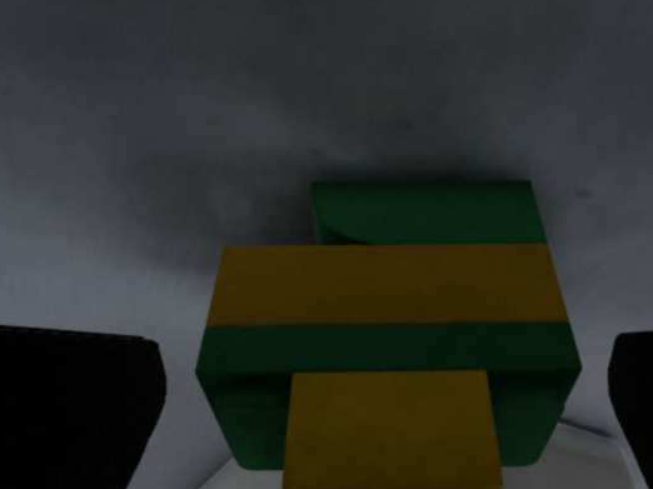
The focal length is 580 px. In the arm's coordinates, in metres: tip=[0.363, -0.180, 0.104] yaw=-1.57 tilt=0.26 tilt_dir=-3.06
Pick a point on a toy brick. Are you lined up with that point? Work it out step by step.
Toy brick: pixel (255, 299)
Where the gripper would land: (380, 170)
Offset right in the image ≈ -0.022 m
Offset up in the image ≈ -0.002 m
Image right, in the arm's axes = (cos(yaw), sin(yaw)) = (cos(-1.57), sin(-1.57)) = (0.001, -1.000)
Image up, in the arm's axes = (-sin(yaw), cos(yaw)) = (1.000, 0.001)
Move = offset right · image right + offset up · image up = -0.022 · (0.001, -1.000) + (-0.002) · (1.000, 0.001) = (-0.002, 0.022) m
New position = tip + move = (0.363, -0.180) + (-0.002, 0.022) = (0.361, -0.158) m
Length of the move = √((-0.002)² + 0.022²) = 0.022 m
Lined up (within 0.02 m)? 0.022 ≥ 0.02, so no
